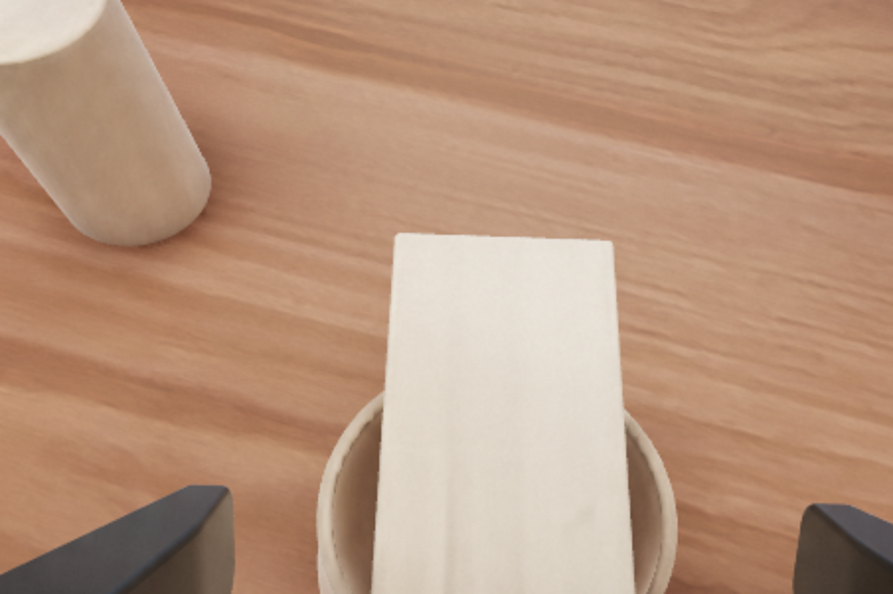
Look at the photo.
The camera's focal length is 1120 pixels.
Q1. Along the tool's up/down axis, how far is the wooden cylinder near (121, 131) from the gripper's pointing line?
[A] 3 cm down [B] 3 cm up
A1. [B]

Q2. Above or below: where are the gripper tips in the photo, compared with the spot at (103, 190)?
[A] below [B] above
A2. [A]

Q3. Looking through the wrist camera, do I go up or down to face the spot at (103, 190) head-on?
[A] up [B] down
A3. [A]

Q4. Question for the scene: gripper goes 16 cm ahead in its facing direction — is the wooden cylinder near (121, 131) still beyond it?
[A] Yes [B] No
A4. [B]

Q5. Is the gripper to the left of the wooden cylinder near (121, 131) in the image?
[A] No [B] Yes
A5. [A]

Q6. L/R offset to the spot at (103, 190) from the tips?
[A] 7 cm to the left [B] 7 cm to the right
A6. [A]

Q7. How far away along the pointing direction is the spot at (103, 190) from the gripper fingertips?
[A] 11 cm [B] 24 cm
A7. [A]

